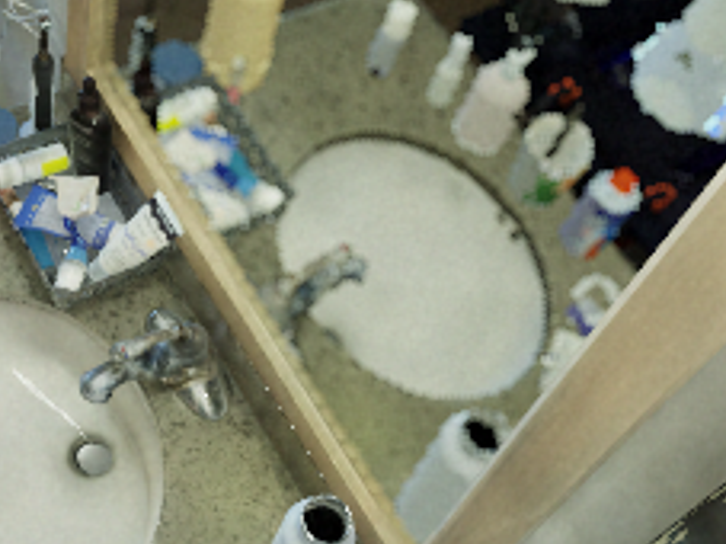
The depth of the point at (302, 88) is 111.2 centimetres.
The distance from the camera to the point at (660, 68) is 72.8 centimetres.
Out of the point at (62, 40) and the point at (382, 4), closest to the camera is the point at (382, 4).
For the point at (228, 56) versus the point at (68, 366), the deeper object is the point at (68, 366).
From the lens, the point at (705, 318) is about 75.8 centimetres away.
